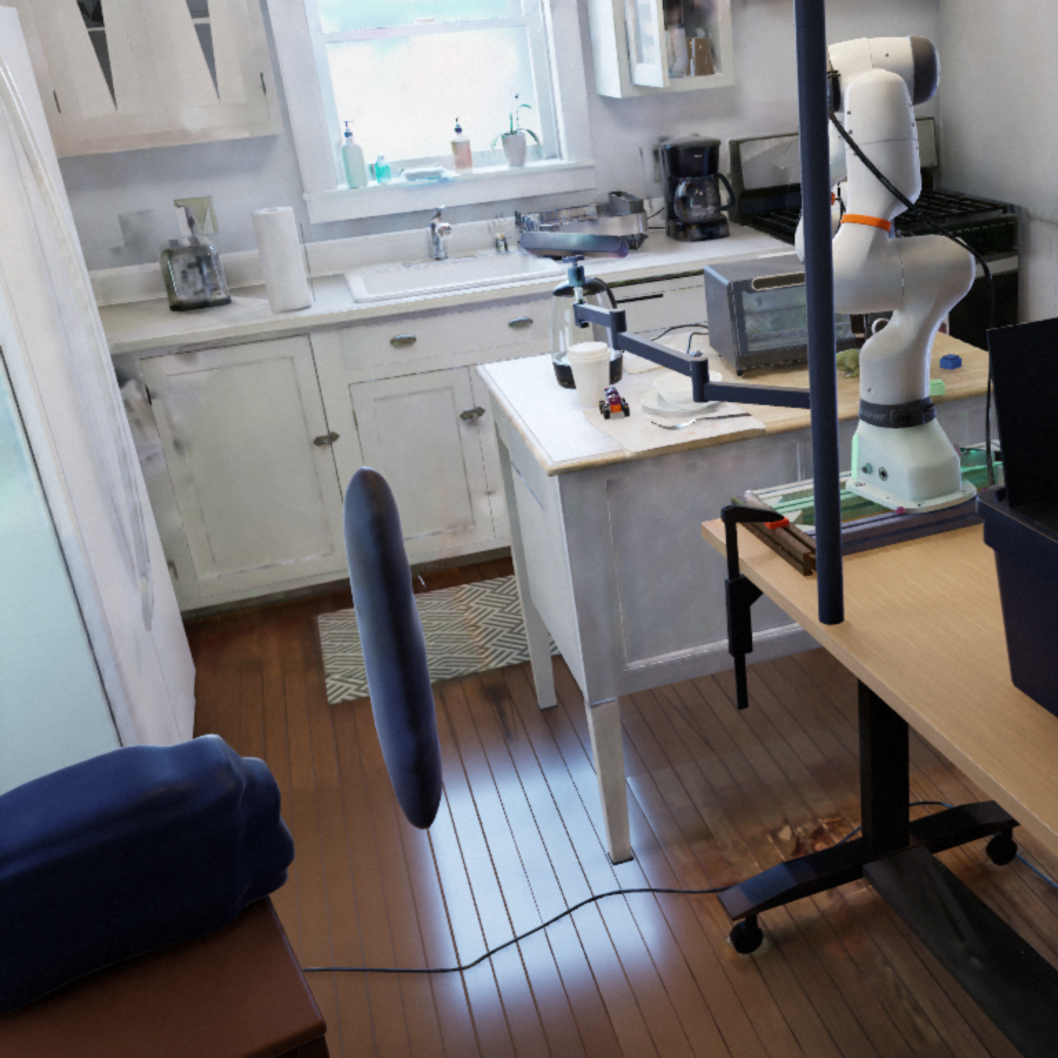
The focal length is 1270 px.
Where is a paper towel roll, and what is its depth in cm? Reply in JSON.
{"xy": [283, 247], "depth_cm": 359.4}
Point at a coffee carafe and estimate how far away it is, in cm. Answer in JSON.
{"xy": [701, 193], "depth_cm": 417.7}
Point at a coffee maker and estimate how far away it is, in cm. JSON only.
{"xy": [681, 150], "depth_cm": 413.9}
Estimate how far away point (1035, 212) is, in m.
4.205
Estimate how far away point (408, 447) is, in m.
3.884
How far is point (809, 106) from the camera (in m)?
1.461
